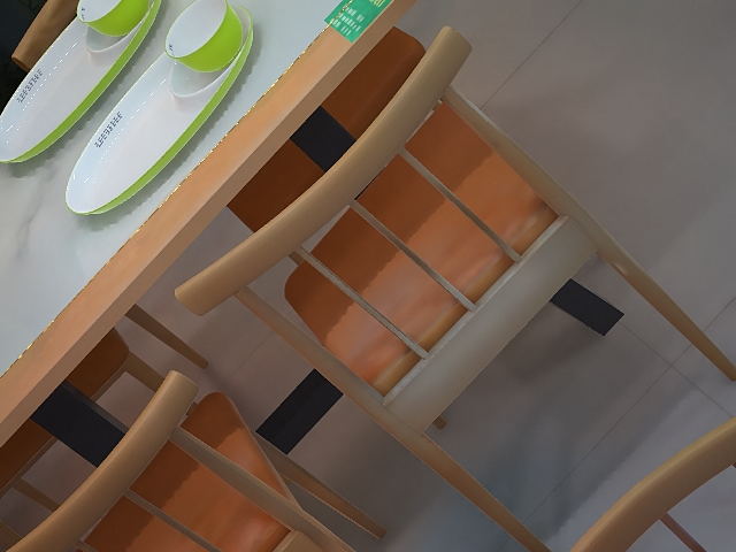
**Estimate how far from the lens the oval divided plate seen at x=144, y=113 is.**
3.21 m.

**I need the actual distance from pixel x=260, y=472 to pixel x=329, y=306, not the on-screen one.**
0.29 m.

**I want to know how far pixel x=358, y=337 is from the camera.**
3.16 m.

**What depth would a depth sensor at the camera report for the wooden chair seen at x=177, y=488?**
3.23 m.

